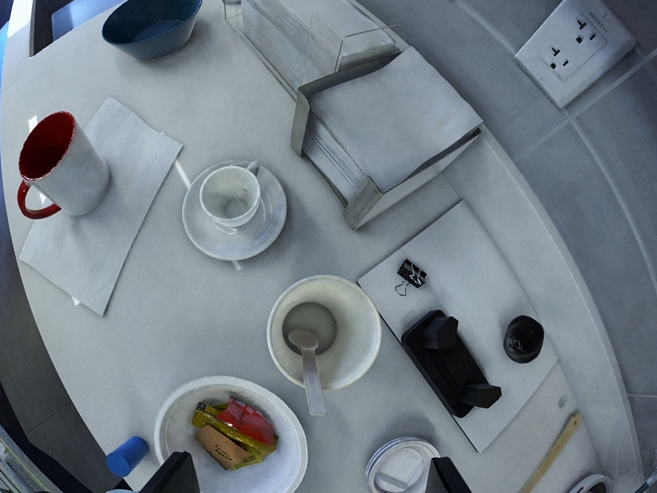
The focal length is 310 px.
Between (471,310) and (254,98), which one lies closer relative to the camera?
(471,310)

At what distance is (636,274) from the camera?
0.222 m

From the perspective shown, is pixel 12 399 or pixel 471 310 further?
pixel 12 399

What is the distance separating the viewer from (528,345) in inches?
12.40

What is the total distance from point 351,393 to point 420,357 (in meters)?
0.089

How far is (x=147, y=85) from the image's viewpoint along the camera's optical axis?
0.378 metres

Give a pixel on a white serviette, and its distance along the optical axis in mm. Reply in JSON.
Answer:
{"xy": [100, 234], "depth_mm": 316}

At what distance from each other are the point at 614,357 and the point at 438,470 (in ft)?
1.393

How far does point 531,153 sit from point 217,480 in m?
0.502

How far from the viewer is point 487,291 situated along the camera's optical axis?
37.8cm

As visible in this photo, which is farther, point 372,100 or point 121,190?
point 121,190

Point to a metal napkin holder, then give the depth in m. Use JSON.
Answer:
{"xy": [365, 201], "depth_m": 0.301}

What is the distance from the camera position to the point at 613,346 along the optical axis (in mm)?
283

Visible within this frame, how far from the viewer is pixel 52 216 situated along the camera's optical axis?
30.7cm

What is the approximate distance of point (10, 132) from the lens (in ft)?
1.044

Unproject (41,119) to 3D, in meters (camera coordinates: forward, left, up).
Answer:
(0.335, 0.487, 0.217)

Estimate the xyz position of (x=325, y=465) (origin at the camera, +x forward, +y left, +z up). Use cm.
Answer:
(29.8, 0.4, -25.4)

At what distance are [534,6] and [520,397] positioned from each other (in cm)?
47.5

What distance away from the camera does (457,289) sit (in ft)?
1.217
